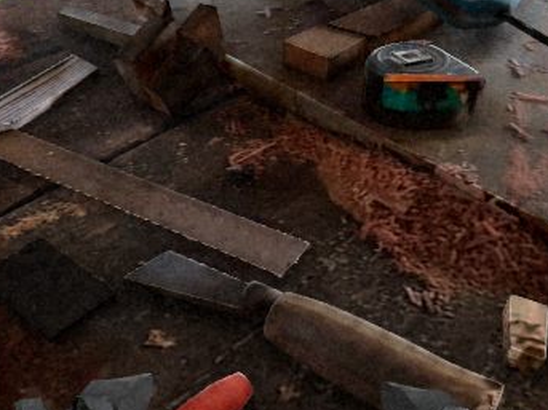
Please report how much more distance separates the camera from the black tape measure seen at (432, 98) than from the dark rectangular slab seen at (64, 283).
Approx. 9.2 centimeters

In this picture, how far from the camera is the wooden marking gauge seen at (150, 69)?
Approx. 57.3 centimeters

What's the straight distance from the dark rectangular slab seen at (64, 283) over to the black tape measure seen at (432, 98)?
Approx. 29.8 centimeters

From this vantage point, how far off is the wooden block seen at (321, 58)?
Approx. 58.0 centimeters

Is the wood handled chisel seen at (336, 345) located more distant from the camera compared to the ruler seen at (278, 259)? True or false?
False

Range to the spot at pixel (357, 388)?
Approx. 34.6 centimeters

